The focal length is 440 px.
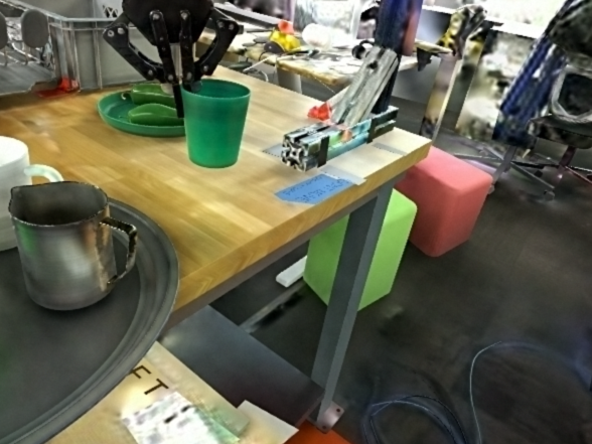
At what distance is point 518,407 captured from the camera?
126.6cm

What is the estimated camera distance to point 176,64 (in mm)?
921

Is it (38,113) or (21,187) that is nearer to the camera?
(21,187)

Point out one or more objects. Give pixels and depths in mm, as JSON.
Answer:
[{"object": "dark green plate", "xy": [109, 109], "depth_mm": 717}, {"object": "silver metal pitcher", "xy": [70, 214], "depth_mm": 362}, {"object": "green cup", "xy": [207, 149], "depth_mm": 472}, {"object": "grey dish rack", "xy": [10, 19], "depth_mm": 670}]

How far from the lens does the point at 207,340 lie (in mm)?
1134

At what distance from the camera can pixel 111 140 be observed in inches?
24.72

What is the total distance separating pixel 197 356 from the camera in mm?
1086

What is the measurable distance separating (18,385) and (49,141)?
0.413 metres

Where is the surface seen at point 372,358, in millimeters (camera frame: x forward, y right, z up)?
(1343, 234, -422)

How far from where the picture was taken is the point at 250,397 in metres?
1.010

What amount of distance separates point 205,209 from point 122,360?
0.231 metres

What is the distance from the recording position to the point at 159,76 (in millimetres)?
440

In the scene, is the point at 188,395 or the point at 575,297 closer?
the point at 188,395

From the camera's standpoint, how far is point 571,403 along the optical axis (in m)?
1.306

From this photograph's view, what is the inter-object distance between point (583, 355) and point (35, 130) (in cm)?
170.7

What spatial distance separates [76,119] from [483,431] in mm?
1227

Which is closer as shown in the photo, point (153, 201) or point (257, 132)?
point (153, 201)

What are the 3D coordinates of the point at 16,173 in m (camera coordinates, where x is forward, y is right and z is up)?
(0.367, -0.236, 0.041)
